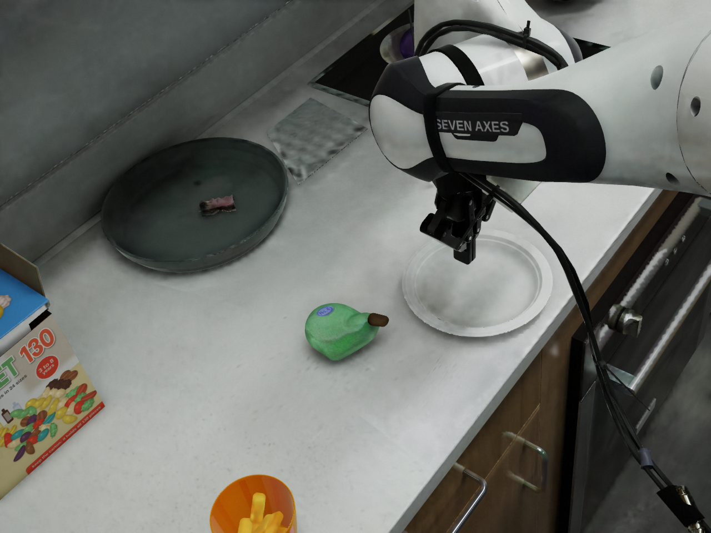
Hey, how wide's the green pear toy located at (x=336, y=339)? 75mm
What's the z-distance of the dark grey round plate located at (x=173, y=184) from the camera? 1243mm
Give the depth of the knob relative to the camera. 1200mm
